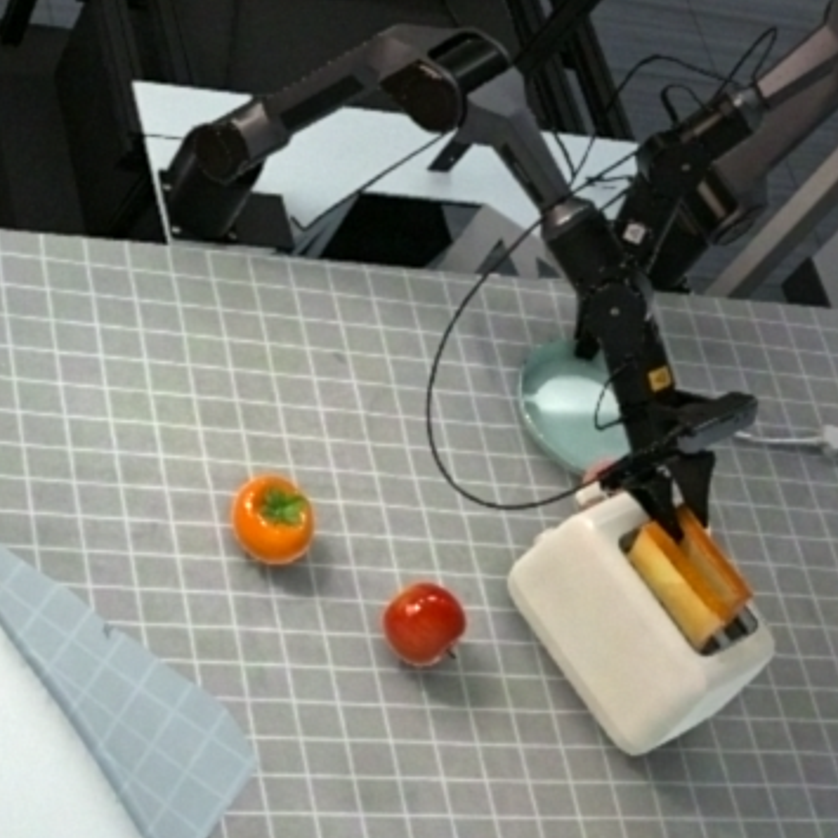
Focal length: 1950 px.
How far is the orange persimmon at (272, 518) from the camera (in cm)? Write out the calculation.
Real size: about 8.6 cm
Edges: (242, 488), (304, 550)
Size in pixels = sqrt((304 - 242)^2 + (550 - 488)^2) = 88 px
Distance from the camera = focal length * real size / size in pixels = 1950 * 8.6 / 88 = 190.6 cm
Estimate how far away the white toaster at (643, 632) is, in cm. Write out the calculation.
Real size: about 24.3 cm
Edges: (543, 532), (719, 709)
Size in pixels = sqrt((719 - 543)^2 + (709 - 532)^2) = 250 px
Distance from the camera = focal length * real size / size in pixels = 1950 * 24.3 / 250 = 189.5 cm
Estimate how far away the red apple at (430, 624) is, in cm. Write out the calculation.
Real size: about 8.1 cm
Edges: (383, 624), (467, 624)
Size in pixels = 467 - 383 = 84 px
Distance from the camera = focal length * real size / size in pixels = 1950 * 8.1 / 84 = 188.0 cm
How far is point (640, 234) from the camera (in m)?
2.103
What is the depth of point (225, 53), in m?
2.319
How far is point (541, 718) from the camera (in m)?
1.956
